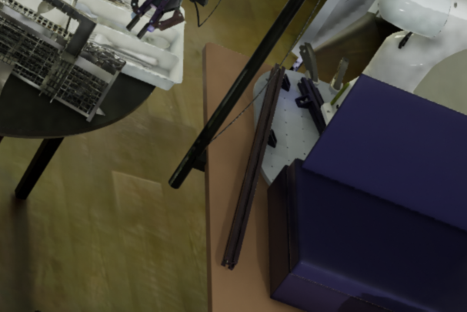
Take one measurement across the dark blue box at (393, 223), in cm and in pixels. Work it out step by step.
Actual span: about 40.9 cm
Opposite edges: (365, 301), (438, 104)
Span in the image = sqrt((438 - 365)^2 + (301 - 104)^2) = 210 px
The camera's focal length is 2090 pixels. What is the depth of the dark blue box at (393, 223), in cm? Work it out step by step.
Distance = focal length * actual span / span in the image = 2090 * 40.9 / 210 = 407.1 cm
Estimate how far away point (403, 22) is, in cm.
427.1
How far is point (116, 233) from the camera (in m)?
5.406
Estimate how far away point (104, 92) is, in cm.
444.7
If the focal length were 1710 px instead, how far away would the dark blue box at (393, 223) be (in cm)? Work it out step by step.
Distance = focal length * actual span / span in the image = 1710 * 40.9 / 210 = 333.0 cm
